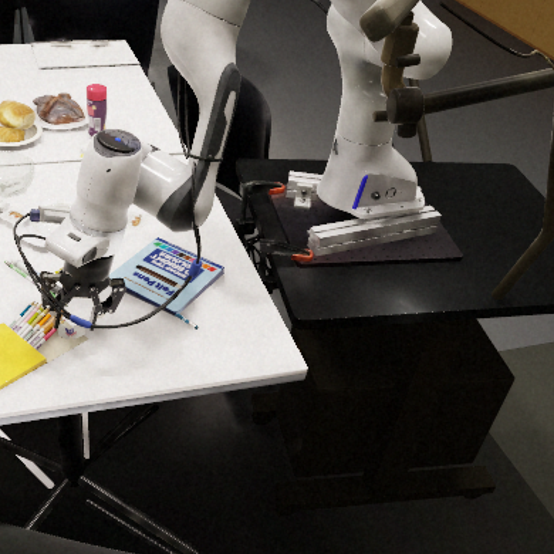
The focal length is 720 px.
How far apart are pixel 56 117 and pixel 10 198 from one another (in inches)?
14.01

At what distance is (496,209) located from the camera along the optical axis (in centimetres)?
170.2

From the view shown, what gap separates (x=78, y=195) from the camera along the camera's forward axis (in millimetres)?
1039

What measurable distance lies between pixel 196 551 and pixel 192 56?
1.18 metres

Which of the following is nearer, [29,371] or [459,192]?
[29,371]

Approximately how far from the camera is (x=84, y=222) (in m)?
1.05

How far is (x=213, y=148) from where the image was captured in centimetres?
106.5

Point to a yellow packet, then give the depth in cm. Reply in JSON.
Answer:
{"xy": [3, 352], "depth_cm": 112.9}

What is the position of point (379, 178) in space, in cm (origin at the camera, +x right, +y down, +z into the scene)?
(20.2, -19.4, 145.0)

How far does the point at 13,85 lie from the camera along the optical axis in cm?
195.0

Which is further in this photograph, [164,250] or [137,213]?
[137,213]

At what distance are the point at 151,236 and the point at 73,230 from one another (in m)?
0.41

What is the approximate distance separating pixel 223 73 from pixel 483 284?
0.71 metres

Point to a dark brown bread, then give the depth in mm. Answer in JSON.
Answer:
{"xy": [67, 107], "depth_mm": 1805}

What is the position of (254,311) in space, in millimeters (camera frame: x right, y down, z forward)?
(-40, 64, 1316)

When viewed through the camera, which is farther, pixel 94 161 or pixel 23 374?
pixel 23 374

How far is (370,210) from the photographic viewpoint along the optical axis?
4.849ft

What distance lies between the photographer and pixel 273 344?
1.25 m

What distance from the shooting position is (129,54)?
7.228 feet
